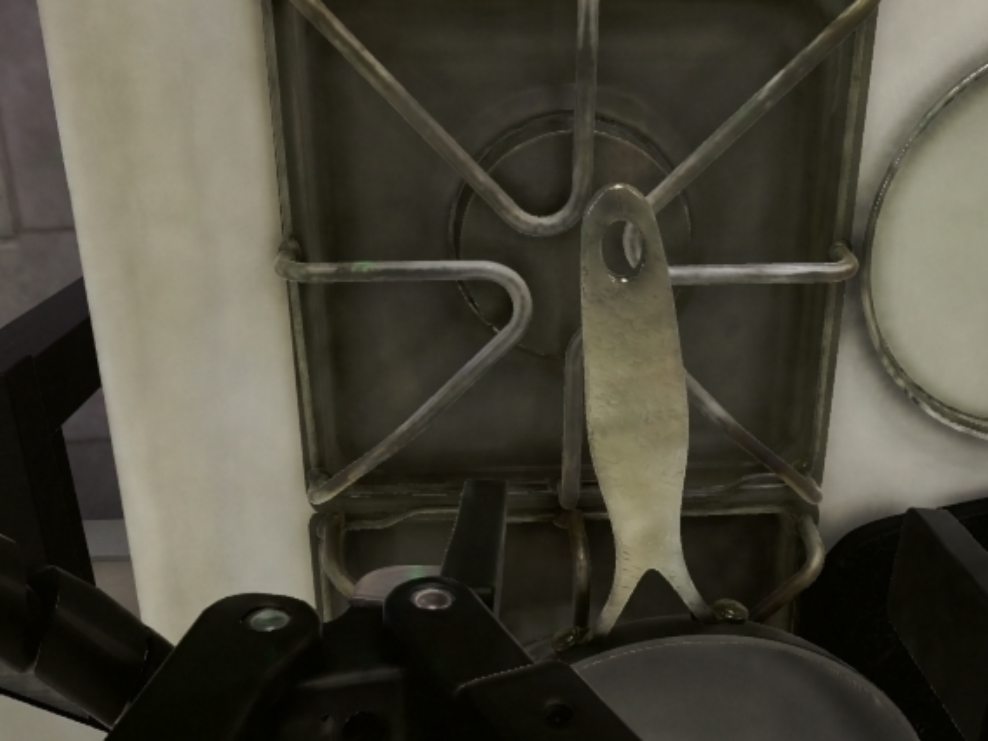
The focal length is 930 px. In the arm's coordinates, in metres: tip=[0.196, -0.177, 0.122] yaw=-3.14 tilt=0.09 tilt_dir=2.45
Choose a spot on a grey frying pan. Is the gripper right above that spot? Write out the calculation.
Grey frying pan: pixel (776, 693)
Where the gripper would land: (618, 351)
Offset right in the image ~ 0.096 m
Offset up in the image ~ -0.178 m
Image right, in the arm's axes = (cos(yaw), sin(yaw)) = (cos(-3.14), sin(-3.14)) = (-1.000, -0.002)
Image up, in the arm's axes = (-sin(yaw), cos(yaw)) = (0.002, -1.000)
Move = offset right * image right + offset up * image up = 0.096 * (-1.000, -0.002) + (-0.178) * (0.002, -1.000) = (-0.096, 0.178) m
Target = tip + move = (0.196, -0.177) + (-0.096, 0.178) = (0.100, 0.001) m
Length of the move = sqrt((-0.096)**2 + 0.178**2) = 0.202 m
Lined up (within 0.02 m)? 0.202 >= 0.02, so no
